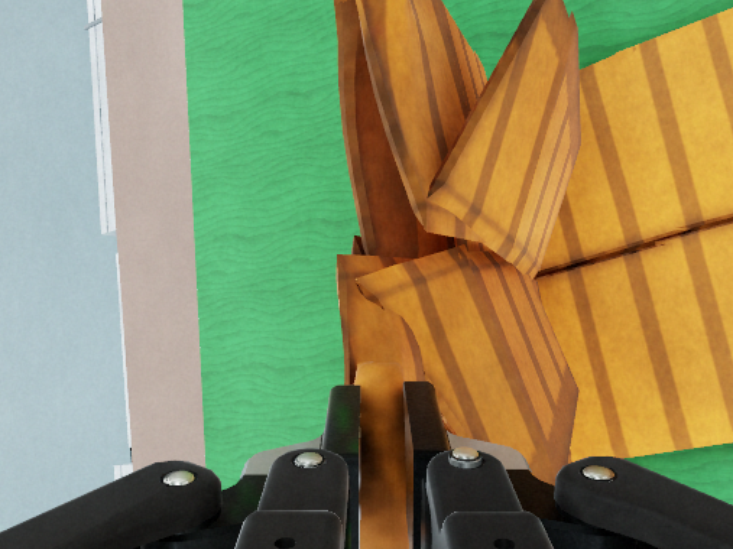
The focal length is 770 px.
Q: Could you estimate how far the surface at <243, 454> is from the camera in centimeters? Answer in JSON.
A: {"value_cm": 45.7}
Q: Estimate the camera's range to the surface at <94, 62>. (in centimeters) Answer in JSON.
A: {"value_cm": 67.6}
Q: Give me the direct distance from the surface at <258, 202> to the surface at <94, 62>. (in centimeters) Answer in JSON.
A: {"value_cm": 30.8}
